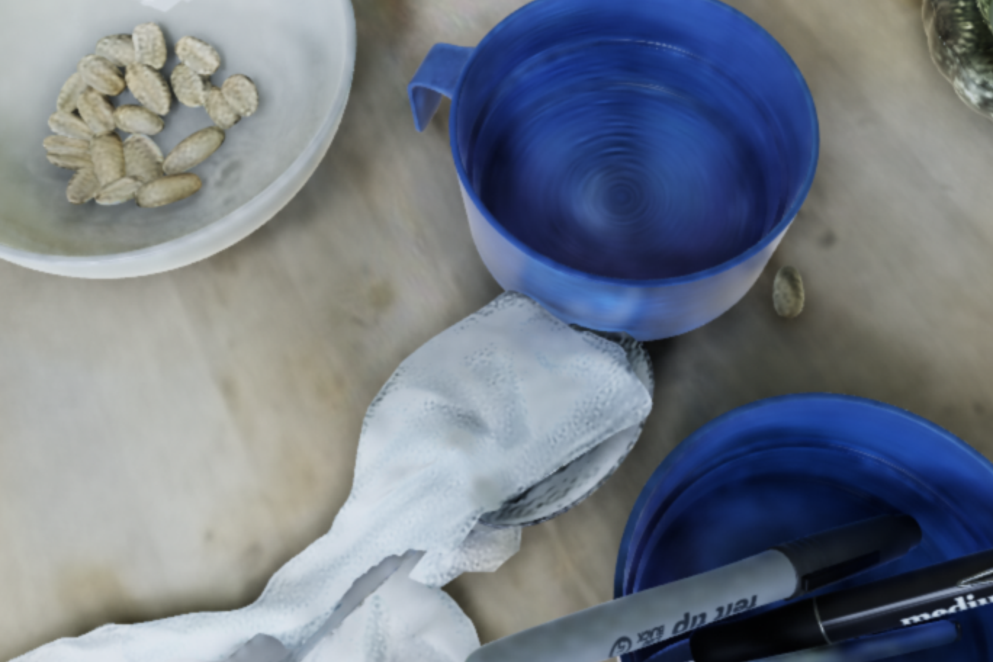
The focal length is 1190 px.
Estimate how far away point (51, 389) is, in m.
0.360
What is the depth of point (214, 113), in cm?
39.6
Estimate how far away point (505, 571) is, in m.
0.328
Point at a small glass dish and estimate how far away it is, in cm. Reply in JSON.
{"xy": [990, 71], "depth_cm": 37.3}
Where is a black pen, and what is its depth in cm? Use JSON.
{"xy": [941, 582], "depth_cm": 27.8}
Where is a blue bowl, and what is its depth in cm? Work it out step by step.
Location: (587, 167)
Opposite edges: (471, 234), (798, 67)
Size in the image = √((798 − 471)² + (234 − 67)²) = 367 px
Actual size ≈ 10.9 cm
Depth = focal length × actual size / size in the image = 1190 × 10.9 / 367 = 35.3 cm
